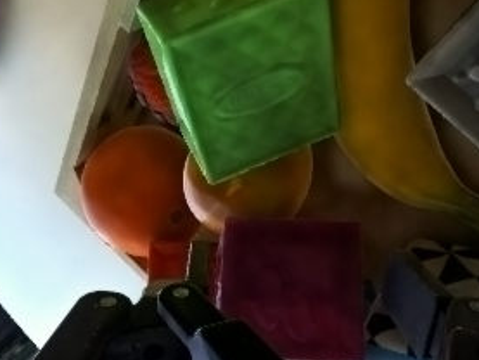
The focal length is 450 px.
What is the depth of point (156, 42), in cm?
17.8
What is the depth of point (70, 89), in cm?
30.5
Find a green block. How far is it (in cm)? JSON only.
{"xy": [246, 21], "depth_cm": 13.7}
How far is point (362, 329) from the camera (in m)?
0.17
